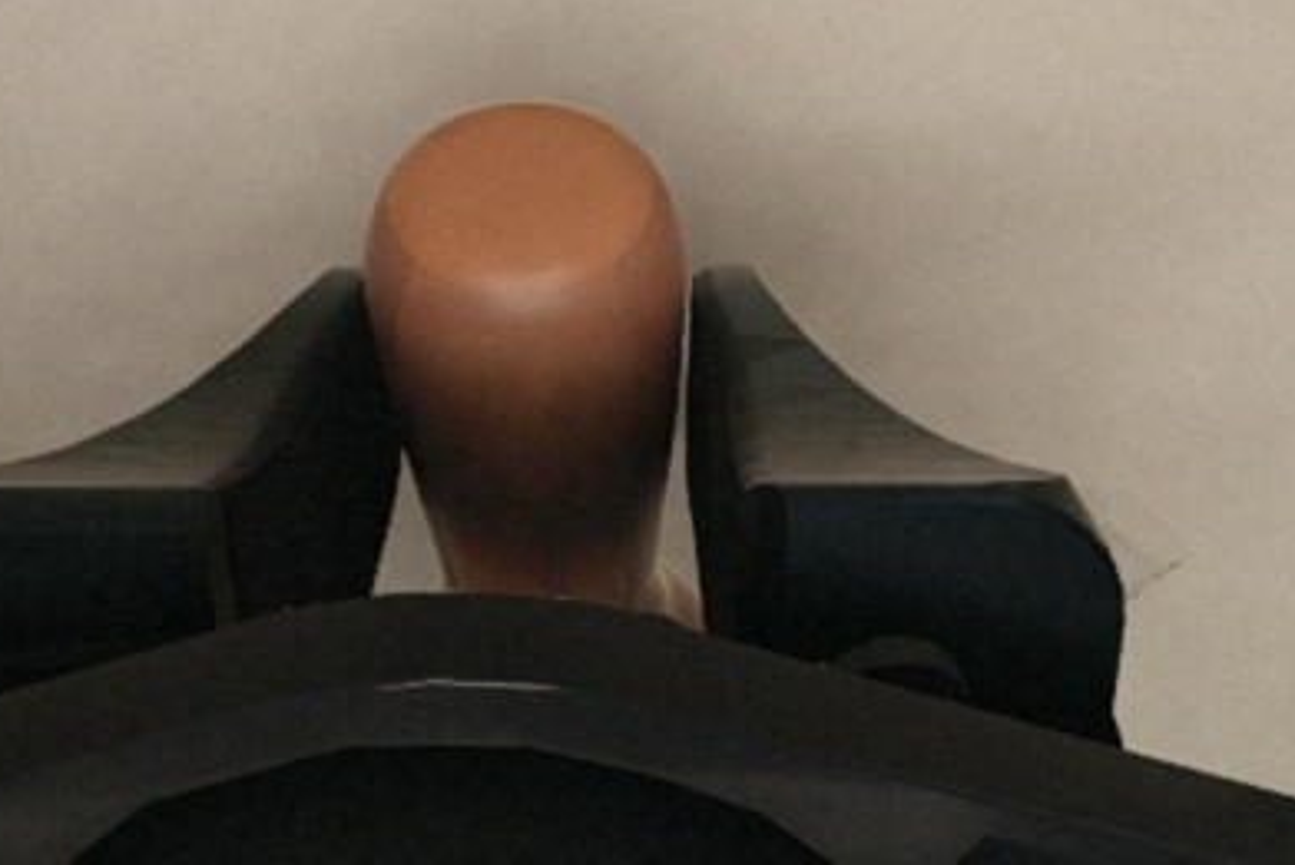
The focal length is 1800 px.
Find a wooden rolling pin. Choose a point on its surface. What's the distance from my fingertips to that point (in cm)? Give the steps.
Where the fingertips would meet: pixel (542, 354), depth ≈ 18.4 cm
Wooden rolling pin: pixel (515, 442), depth ≈ 15.5 cm
Ahead = object depth - fingertip depth = 15.5 - 18.4 = -2.9 cm
Right of the fingertips ≈ -0.1 cm
Down from the fingertips ≈ 0.6 cm
Total distance = sqrt(ahead^2 + right^2 + down^2) = sqrt((-2.9)^2 + (-0.1)^2 + 0.6^2) = 3.0 cm
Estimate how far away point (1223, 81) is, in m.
0.28
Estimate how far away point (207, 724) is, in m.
0.09
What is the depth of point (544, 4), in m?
0.26
